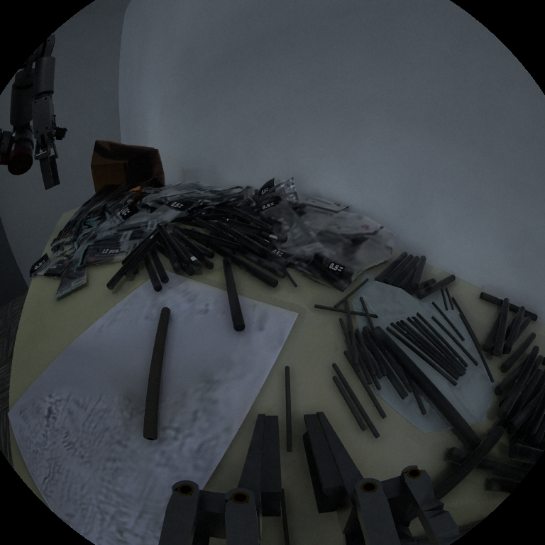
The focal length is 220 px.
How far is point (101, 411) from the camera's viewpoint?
0.12 meters

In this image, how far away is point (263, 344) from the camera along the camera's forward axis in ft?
0.63

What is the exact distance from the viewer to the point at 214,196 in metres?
0.55

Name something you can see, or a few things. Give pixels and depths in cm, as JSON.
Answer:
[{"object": "printed plastic packet", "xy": [200, 194], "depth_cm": 54.7}, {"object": "crumpled plastic wrapper", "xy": [257, 194], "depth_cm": 48.6}, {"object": "thick dark grey rod", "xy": [442, 399], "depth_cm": 11.7}, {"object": "thin dark grey rod", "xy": [288, 397], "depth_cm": 14.6}]

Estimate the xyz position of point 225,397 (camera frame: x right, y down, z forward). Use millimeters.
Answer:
(-35, 93, 146)

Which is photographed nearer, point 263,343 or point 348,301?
point 263,343

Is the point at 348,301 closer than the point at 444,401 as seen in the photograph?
No

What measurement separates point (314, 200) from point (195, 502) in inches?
17.45

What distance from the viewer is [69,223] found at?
1.604 feet

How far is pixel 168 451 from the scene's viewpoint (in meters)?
0.10

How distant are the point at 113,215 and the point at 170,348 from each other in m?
0.44

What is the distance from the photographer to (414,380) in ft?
0.47

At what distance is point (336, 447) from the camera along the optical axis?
78mm

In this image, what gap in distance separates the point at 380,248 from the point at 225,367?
272 mm

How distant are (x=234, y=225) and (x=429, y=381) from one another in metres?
0.38

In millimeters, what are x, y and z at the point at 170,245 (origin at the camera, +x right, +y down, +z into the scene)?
(-153, -41, 312)

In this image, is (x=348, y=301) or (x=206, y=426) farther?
(x=348, y=301)

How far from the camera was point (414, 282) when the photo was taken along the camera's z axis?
23.9 centimetres
